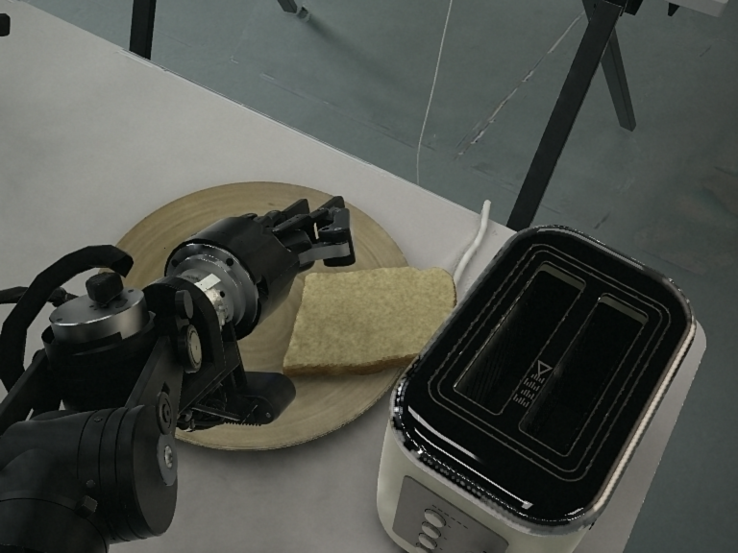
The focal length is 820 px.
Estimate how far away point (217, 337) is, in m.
0.504
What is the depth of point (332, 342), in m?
0.728
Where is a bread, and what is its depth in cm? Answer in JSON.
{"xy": [382, 324], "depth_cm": 73.5}
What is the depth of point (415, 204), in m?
0.883
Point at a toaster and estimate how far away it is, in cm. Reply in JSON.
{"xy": [479, 453], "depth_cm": 51.6}
